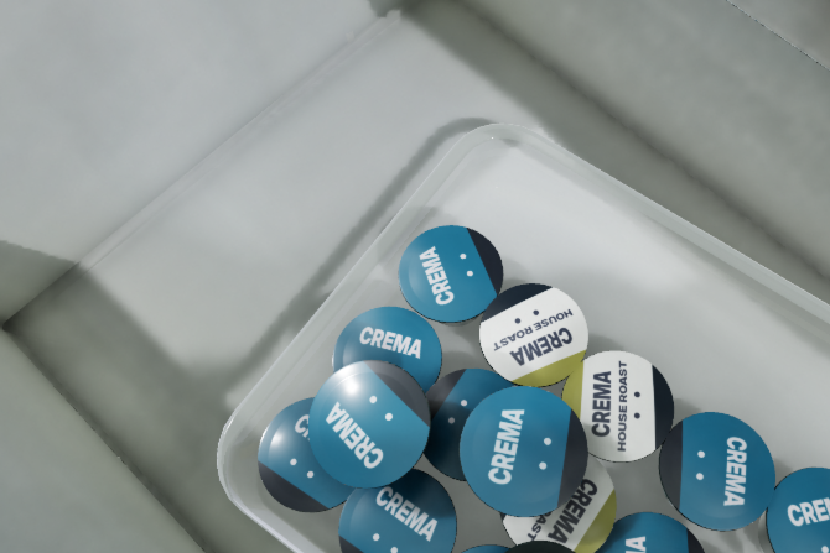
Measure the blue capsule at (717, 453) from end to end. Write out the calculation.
Physical size ≈ 3.9 cm
Edge pixels: (717, 411), (717, 530)
Size in pixels = 530 - 411 = 119 px
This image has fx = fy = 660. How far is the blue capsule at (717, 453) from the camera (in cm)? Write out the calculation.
Distance from the camera = focal length × physical size / size in pixels = 660 × 3.9 / 119 = 21.6 cm
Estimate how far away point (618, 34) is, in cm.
26.7
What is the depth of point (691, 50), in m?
0.25
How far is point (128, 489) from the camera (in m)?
0.23
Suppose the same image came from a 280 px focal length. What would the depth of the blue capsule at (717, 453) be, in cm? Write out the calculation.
Distance from the camera = focal length × physical size / size in pixels = 280 × 3.9 / 119 = 9.2 cm
